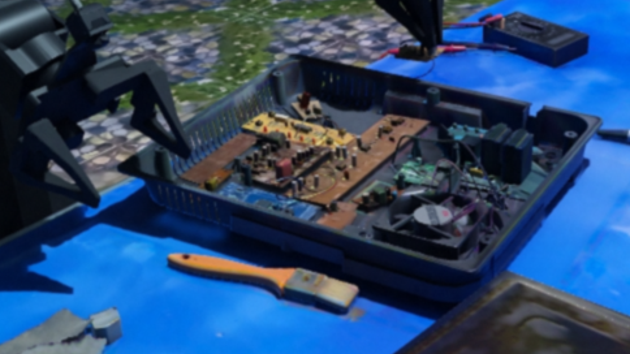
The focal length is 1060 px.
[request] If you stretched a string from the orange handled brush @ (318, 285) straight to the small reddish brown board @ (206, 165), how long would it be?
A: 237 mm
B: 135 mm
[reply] A
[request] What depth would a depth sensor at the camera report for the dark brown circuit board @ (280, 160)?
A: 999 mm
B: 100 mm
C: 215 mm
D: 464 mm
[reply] A
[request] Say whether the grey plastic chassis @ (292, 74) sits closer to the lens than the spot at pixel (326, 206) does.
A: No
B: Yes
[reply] A
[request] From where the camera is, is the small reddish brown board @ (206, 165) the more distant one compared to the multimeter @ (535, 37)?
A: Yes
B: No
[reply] B
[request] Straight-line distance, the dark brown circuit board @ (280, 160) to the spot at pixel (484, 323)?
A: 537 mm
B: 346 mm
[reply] B
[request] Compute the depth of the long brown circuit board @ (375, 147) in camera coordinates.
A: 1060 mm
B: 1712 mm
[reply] A
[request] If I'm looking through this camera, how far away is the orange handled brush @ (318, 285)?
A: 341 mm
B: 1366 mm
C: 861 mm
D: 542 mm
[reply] C
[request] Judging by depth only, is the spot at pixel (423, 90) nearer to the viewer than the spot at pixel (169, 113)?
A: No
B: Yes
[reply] A
